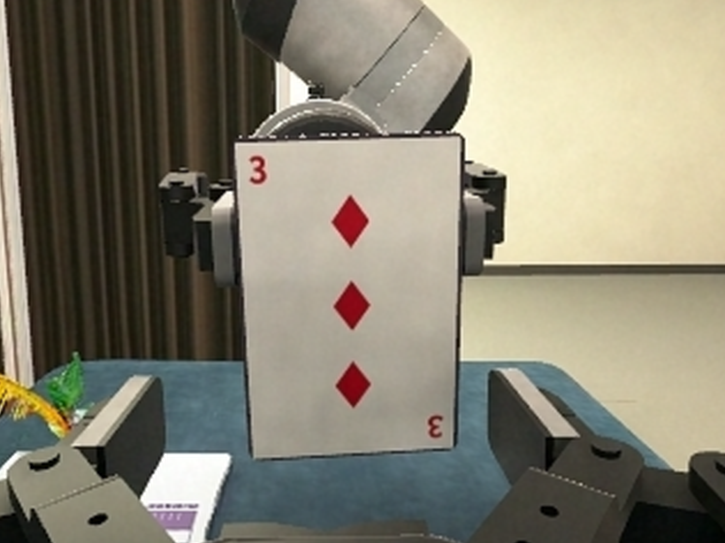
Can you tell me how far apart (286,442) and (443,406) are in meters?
0.045

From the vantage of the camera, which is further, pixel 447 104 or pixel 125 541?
pixel 447 104

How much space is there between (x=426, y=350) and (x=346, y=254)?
3.6 cm

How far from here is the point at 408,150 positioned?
0.454 ft

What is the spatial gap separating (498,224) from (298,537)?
139 millimetres

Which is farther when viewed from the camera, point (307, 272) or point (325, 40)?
point (325, 40)

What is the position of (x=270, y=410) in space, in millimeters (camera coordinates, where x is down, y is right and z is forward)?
(38, -26, 153)

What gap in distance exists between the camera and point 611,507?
81 millimetres

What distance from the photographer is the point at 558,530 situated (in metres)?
0.075

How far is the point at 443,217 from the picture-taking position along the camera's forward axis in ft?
0.474

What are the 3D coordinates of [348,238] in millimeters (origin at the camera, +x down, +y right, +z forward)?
(-9, -4, 143)

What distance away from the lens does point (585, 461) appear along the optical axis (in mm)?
100

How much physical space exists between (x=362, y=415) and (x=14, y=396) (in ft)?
1.340

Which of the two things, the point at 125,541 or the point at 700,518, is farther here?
the point at 700,518

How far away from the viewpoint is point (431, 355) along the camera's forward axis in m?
0.155

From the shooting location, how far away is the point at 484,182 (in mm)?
192

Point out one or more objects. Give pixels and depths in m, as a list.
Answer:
- colorful ornament [65, 415]: 0.492 m

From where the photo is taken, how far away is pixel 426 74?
1.142 ft
